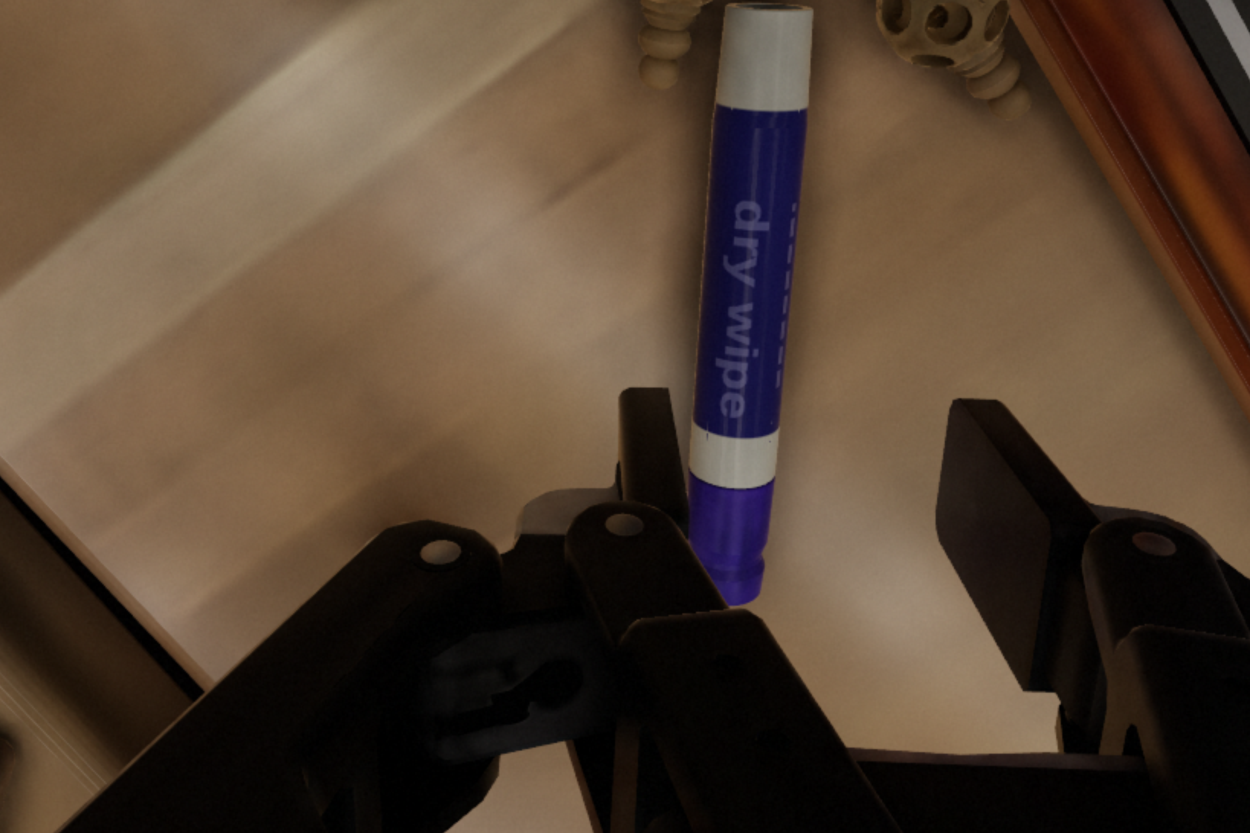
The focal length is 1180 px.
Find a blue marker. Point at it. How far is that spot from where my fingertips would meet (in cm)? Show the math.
Where the fingertips would meet: pixel (802, 447), depth: about 16.7 cm
Blue marker: pixel (742, 171), depth: about 21.0 cm
Ahead = object depth - fingertip depth = 21.0 - 16.7 = 4.3 cm
Right of the fingertips: about -0.2 cm
Down from the fingertips: about -4.3 cm
Total distance = sqrt(ahead^2 + right^2 + down^2) = sqrt(4.3^2 + (-0.2)^2 + (-4.3)^2) = 6.1 cm
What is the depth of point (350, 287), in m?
0.238
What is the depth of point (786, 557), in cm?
25.2
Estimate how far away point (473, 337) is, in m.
0.240
